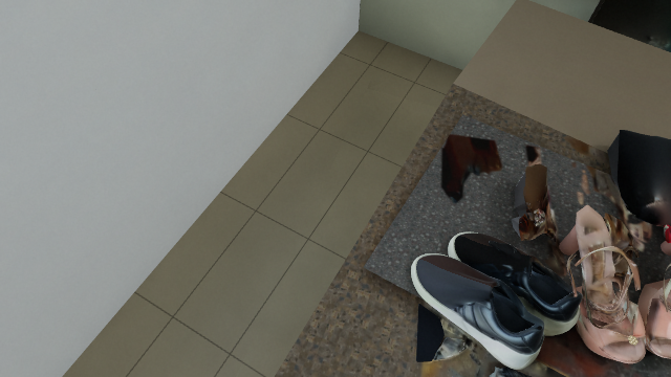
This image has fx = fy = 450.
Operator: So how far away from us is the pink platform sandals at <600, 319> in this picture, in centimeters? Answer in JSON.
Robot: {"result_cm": 80.9}
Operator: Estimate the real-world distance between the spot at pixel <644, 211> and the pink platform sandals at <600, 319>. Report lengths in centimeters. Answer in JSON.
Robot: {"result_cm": 30.1}
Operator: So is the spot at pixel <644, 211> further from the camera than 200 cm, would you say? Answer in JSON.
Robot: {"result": false}
